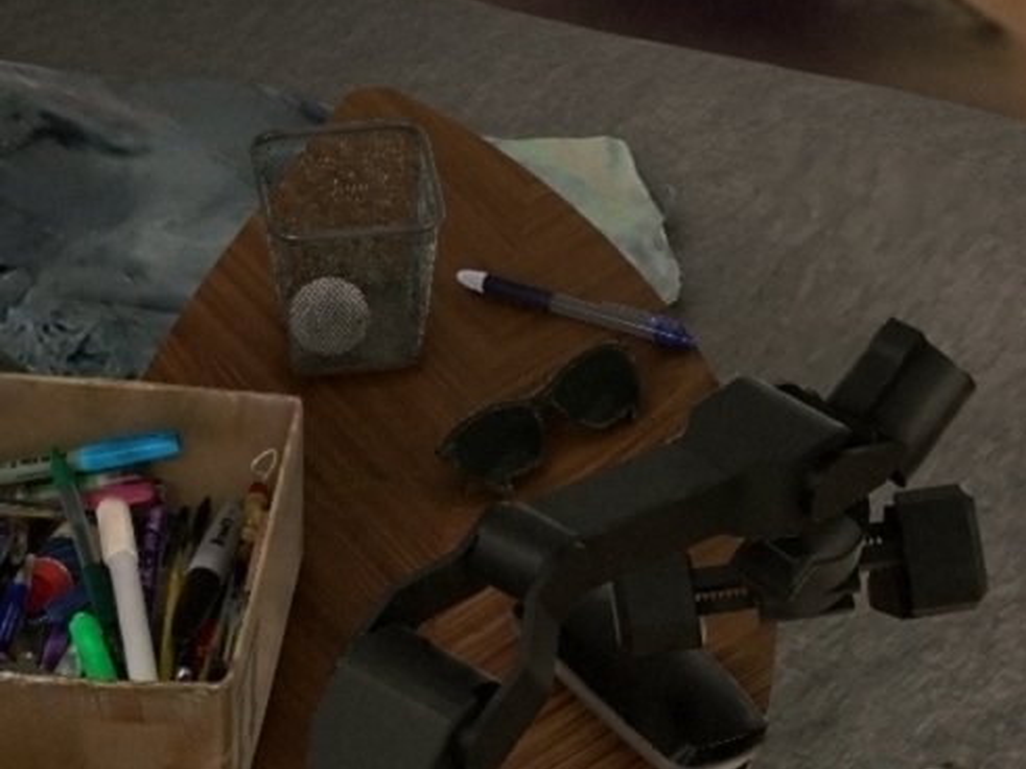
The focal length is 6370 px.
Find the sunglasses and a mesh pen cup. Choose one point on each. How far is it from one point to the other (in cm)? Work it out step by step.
Sunglasses: pixel (490, 441), depth ≈ 341.5 cm
Mesh pen cup: pixel (389, 350), depth ≈ 350.2 cm
Offset across the image ≈ 8.1 cm
Depth offset = 350.2 − 341.5 = 8.7 cm
Straight-line distance = √(offset across the image² + depth offset²) = √(8.1² + 8.7²) = 11.9 cm
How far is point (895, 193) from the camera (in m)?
4.453
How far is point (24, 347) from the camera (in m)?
4.152
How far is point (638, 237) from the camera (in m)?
4.338
